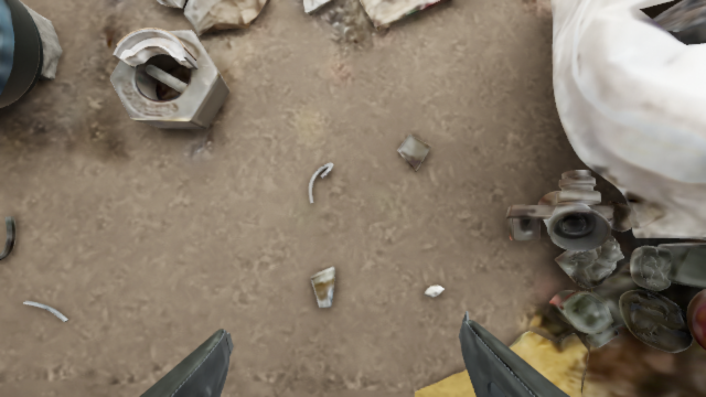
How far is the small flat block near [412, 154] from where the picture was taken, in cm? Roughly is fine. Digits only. 40
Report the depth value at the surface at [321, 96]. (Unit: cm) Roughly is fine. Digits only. 42
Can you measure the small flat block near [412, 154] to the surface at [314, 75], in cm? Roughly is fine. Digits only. 23
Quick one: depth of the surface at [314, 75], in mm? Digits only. 420
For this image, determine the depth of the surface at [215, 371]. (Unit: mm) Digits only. 81
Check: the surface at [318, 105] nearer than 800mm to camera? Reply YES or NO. YES
